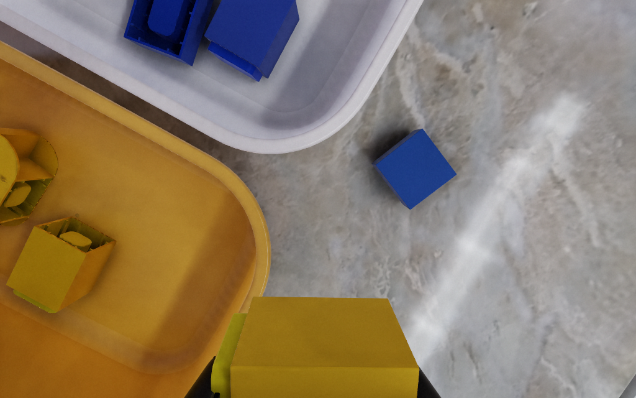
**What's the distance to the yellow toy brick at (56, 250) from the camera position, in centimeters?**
I'd estimate 20.9 centimeters.

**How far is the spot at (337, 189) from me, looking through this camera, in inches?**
The camera is 9.3 inches from the spot at (337, 189).

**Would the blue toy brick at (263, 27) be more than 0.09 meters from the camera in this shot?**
yes

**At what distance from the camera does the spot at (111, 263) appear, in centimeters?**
24.1 centimeters or so.

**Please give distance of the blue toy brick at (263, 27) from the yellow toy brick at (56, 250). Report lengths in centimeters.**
Approximately 16.3 centimeters.

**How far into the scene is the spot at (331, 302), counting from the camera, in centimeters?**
I'd say 10.5 centimeters.

